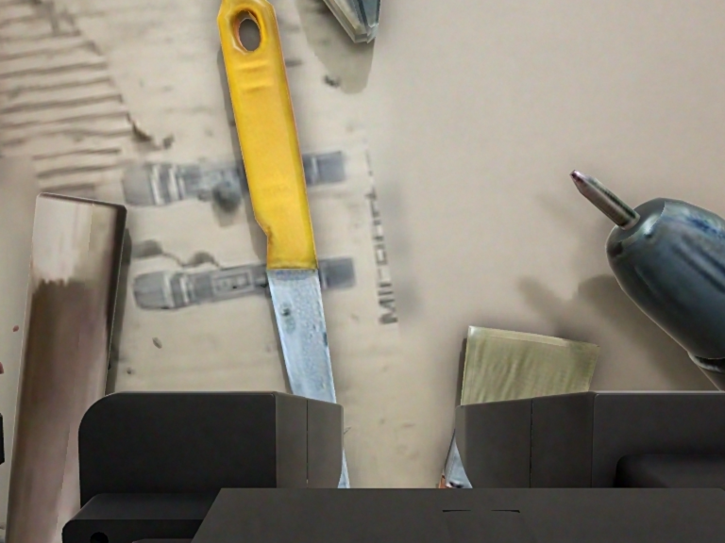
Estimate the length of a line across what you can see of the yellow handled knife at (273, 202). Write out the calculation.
Real size ≈ 2.2 cm
Edge pixels: (253, 206), (307, 196)
Apparent size = √((307 - 253)² + (206 - 196)²) = 55 px
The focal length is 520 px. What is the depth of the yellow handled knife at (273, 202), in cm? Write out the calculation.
Distance from the camera = focal length · real size / apparent size = 520 · 2.2 / 55 = 20.8 cm
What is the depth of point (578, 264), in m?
0.224
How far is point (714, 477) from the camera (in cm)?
6.8
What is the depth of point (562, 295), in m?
0.225
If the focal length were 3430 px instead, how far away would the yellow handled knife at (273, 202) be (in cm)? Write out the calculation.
Distance from the camera = focal length · real size / apparent size = 3430 · 2.2 / 55 = 137.2 cm
